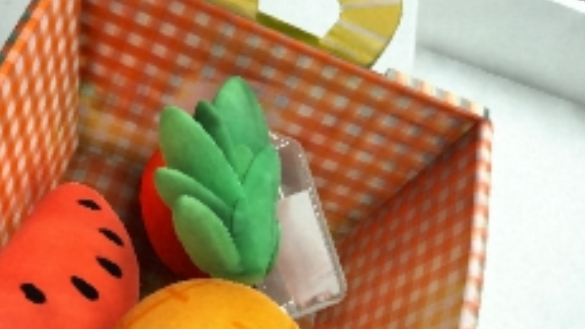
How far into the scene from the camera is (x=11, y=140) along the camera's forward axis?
32.1 centimetres

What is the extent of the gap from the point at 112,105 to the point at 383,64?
17.8 cm

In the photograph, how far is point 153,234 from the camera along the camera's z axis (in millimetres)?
365

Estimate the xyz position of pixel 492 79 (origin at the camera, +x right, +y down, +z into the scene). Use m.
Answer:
(0.170, -0.072, 0.772)

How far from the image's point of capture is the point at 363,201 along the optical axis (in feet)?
1.32

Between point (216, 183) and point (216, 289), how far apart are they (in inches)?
1.54

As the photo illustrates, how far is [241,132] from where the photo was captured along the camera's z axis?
33.9cm

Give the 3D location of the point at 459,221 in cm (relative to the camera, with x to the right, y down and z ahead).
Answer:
(6.3, 2.2, 34.1)

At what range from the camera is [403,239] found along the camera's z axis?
371mm

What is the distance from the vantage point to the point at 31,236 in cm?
32.3

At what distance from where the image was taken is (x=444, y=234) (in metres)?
0.35

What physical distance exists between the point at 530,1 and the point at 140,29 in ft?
1.41

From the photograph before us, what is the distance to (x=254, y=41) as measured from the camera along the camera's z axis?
358mm

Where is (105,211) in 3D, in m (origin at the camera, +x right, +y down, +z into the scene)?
(-0.073, 0.018, 0.357)

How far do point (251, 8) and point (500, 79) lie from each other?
1.521 ft

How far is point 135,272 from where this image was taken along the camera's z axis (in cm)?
33.9
